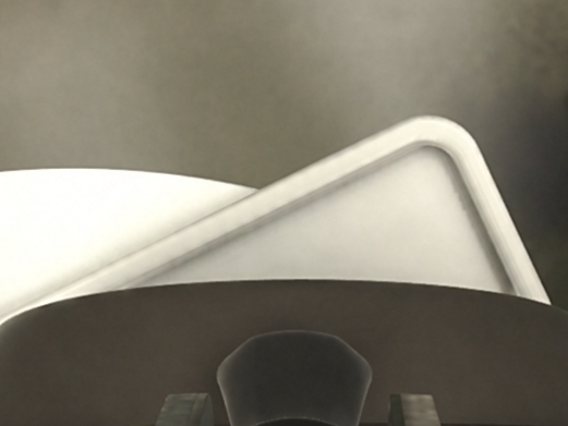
> Tell me how far into the scene pixel (x=213, y=192) sits, measured from the camera. Tell me briefly.
2.1 feet.
> Give me the range from the camera to pixel (x=520, y=258). Tell me briefly.
About 2.0 feet from the camera.
> Guess how far pixel (x=395, y=88) is from the lens. Tell me briefly.
Roughly 4.5 feet from the viewpoint.
> Looking from the camera, how much further away is pixel (x=360, y=10) than pixel (x=256, y=365)? Tell me briefly.
That's about 3.4 feet.
> Pixel (x=415, y=101) — depth? Tell me briefly.
Maybe 4.5 feet.
> Determine the distance from pixel (x=256, y=365) to pixel (x=415, y=20). Tell me briefly.
About 3.6 feet apart.
